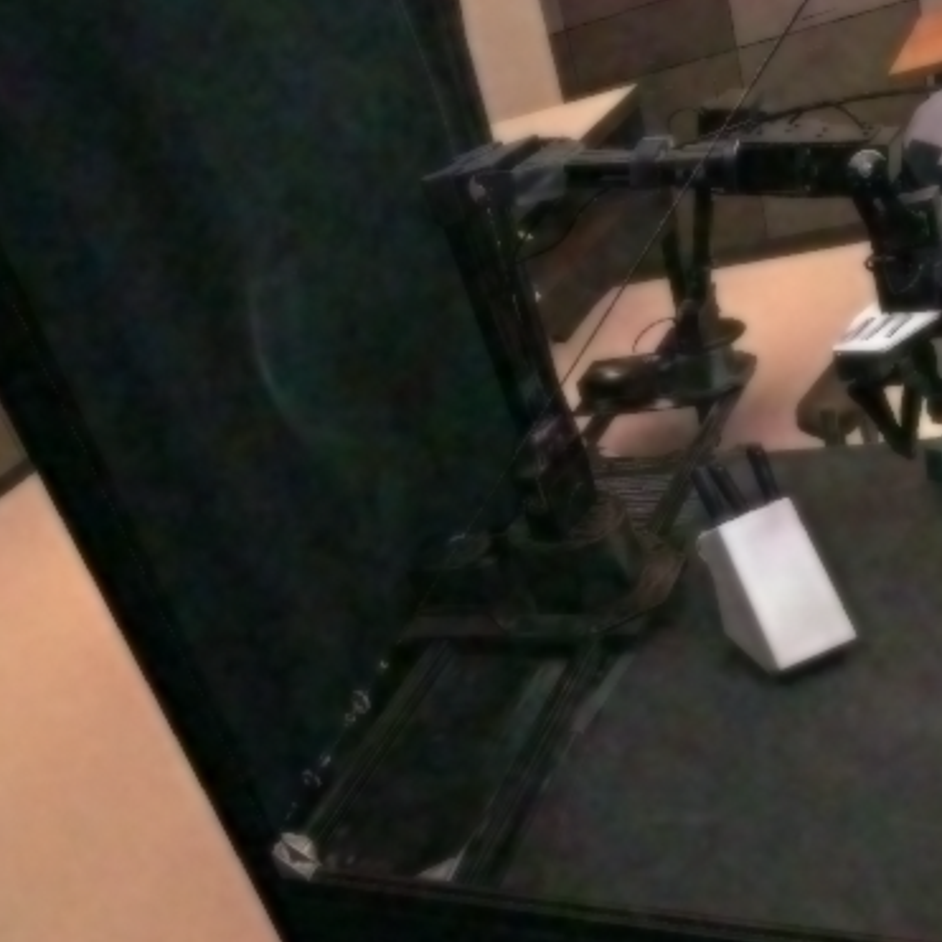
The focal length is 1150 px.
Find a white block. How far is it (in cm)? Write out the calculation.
Pixel: (770, 559)
Endpoints: (734, 518), (804, 662)
Size in the image = √((804 − 734)² + (662 − 518)²) = 160 px
True size ≈ 13.7 cm
Distance from the camera = focal length × true size ÷ size in the image = 1150 × 13.7 ÷ 160 = 98.5 cm
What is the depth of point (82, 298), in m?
0.819
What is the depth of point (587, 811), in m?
0.946
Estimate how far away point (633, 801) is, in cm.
93.8
